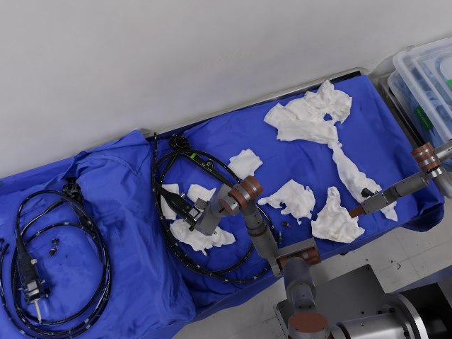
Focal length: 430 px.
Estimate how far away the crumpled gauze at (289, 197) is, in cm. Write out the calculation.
Physical size ≈ 12.5 cm
Edge pixels: (282, 214), (297, 183)
Size in the image = sqrt((297 - 282)^2 + (214 - 183)^2) = 34 px
Distance from the camera = focal length * physical size / size in the image = 430 * 12.5 / 34 = 158.1 cm
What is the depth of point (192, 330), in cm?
210.1
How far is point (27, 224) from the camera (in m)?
1.403
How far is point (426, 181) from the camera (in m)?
1.280
